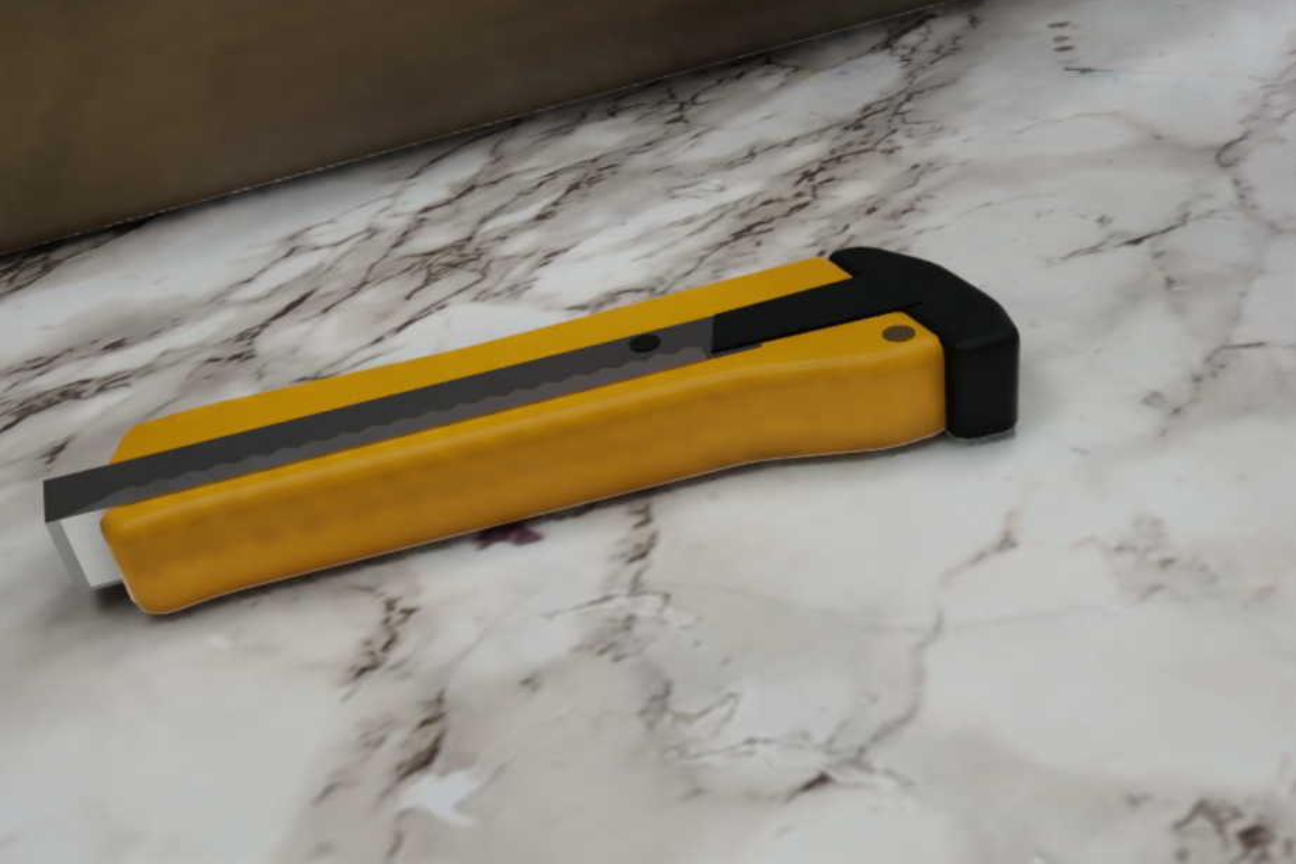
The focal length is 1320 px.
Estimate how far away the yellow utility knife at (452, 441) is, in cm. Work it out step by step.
Real size ≈ 12.9 cm
Endpoints: (48, 529), (1013, 321)
Apparent size = √((1013 - 48)² + (529 - 321)²) = 987 px
Depth = focal length · real size / apparent size = 1320 · 12.9 / 987 = 17.3 cm
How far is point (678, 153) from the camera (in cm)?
29.3
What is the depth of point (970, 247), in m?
0.236
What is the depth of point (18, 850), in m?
0.143
